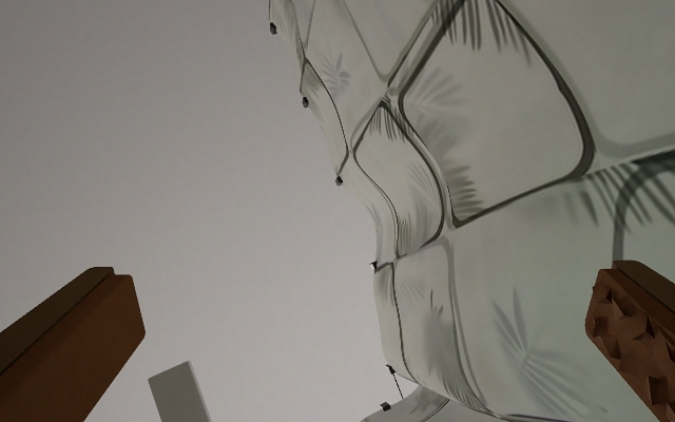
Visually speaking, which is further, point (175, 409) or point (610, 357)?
point (175, 409)

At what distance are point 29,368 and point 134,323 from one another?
0.067 ft

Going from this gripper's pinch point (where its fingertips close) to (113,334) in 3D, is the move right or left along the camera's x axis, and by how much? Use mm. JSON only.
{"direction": "left", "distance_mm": 36}

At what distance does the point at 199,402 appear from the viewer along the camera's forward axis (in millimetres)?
1557

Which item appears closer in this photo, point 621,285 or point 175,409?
point 621,285

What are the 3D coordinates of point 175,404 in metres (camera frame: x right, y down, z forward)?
(-0.622, 0.744, 1.541)

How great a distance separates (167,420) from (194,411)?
3.98 inches

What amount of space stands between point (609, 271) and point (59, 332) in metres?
0.076

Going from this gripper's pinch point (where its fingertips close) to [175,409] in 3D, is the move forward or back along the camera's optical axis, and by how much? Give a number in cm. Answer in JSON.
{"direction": "forward", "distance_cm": 147.2}

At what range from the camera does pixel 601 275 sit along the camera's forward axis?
6.1cm

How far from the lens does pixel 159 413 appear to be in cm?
152.6

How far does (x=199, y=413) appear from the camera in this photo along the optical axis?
1.549 metres

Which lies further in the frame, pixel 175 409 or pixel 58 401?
pixel 175 409

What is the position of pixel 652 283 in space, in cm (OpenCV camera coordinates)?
(4.4, 1.0, 5.6)

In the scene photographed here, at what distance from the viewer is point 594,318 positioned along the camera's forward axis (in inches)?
2.45

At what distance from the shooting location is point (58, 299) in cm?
5.6

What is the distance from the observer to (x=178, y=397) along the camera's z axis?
1549mm

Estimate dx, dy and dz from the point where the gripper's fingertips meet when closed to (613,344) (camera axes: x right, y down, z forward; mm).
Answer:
(36, 4, -7)

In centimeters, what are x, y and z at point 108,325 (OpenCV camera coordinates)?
(-3.3, 1.6, 5.8)

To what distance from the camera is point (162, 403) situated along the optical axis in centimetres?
153.5

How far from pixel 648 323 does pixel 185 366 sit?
1758mm

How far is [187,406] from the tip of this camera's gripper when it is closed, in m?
1.756

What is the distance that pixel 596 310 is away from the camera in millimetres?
62
